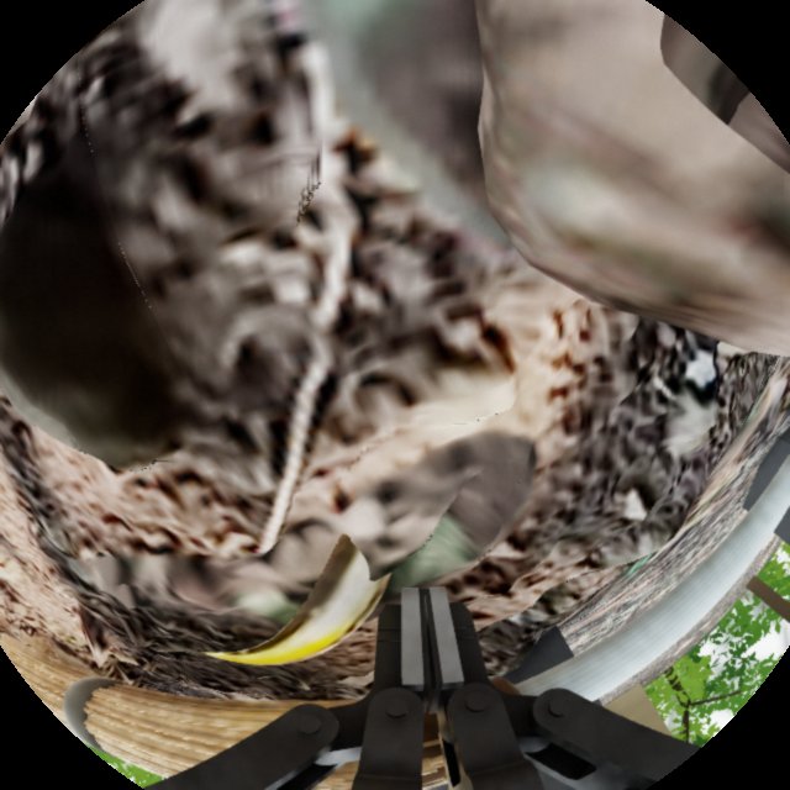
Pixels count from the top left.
[INFO] move to the spot at pixel (549,659) in tool frame: Right: 3.9 inches, down: 5.0 inches, forward: 1.7 inches
[INFO] Up/down (gripper camera) from the gripper's centerline to the spot at pixel (507,675): Down
[INFO] claw alignment to the spot at pixel (716,552): Right: 6.4 inches, down: 0.6 inches
[INFO] the spot at pixel (507,675) left or right of hand: Right
[INFO] fingertip approach distance the spot at pixel (507,675): 1.6 inches
